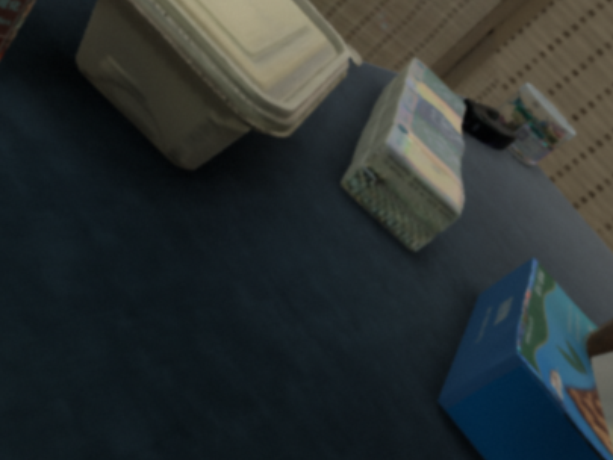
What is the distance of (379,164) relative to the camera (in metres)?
0.41

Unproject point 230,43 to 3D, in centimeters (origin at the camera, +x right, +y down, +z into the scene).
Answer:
(-3.4, -8.4, 27.8)

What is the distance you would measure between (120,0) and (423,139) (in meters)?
0.26

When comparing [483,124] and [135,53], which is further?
[483,124]

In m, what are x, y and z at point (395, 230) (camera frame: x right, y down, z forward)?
(0.059, 0.000, 0.434)

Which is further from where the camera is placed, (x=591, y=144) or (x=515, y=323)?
(x=591, y=144)

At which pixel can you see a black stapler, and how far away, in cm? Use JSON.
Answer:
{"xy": [485, 123], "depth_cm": 78.6}

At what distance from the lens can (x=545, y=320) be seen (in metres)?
0.39

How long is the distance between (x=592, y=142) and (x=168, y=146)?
1057mm

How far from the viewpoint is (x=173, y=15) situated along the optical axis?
0.25 meters

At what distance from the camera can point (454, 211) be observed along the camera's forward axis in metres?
0.42

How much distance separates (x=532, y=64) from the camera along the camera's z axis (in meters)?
1.19

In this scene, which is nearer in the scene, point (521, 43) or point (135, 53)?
point (135, 53)

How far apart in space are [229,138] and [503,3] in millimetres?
1021

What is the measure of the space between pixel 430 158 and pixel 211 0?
21.3 centimetres

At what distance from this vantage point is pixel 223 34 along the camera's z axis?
0.28 metres

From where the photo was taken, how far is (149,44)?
0.882 feet

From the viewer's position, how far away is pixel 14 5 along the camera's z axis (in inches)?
8.80
